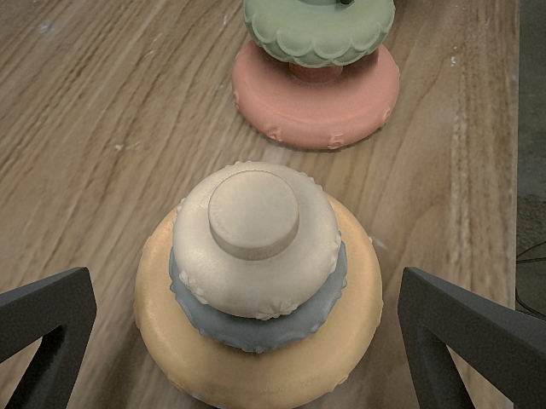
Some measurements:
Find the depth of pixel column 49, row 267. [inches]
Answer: 7.1 inches
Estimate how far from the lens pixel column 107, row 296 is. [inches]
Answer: 6.8 inches
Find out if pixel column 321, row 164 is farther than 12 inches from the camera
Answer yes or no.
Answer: No
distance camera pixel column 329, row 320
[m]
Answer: 0.149 meters
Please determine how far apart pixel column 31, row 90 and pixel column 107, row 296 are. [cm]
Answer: 13.3 centimeters
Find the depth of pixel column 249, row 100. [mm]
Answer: 205 millimeters
